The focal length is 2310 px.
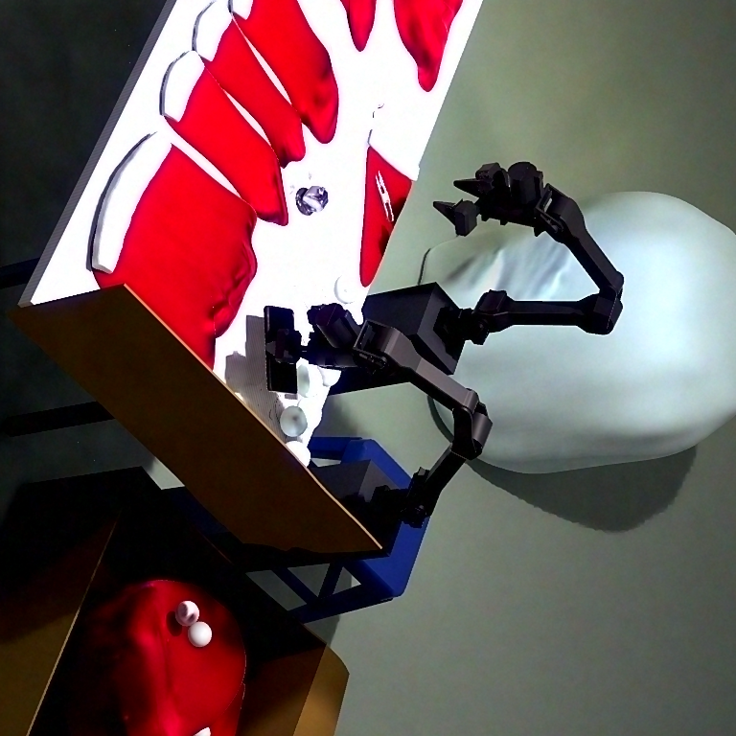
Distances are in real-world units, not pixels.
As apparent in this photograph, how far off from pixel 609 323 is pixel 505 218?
305mm

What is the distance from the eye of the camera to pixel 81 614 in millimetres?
4720

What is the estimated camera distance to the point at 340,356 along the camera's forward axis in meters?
4.214

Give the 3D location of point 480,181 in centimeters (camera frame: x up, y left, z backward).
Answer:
(36.1, -21.8, -448.2)

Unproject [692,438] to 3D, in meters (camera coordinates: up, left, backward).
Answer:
(-0.172, -0.792, -5.643)

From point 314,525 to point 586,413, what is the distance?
149.3cm

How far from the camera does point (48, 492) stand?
4.675 metres

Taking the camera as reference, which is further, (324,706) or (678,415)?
(678,415)

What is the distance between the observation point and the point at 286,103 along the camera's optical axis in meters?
4.530

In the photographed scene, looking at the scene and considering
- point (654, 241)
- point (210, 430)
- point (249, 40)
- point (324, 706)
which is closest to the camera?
point (210, 430)

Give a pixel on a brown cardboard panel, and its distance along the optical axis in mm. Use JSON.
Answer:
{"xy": [89, 349], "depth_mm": 3980}

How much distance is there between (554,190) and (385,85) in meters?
0.508

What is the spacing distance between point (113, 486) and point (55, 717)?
20.84 inches

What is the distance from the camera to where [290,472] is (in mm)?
4105

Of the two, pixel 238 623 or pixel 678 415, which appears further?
pixel 678 415

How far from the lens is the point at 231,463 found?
4145mm

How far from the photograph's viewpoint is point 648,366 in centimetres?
545.2

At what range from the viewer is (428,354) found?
4819 millimetres
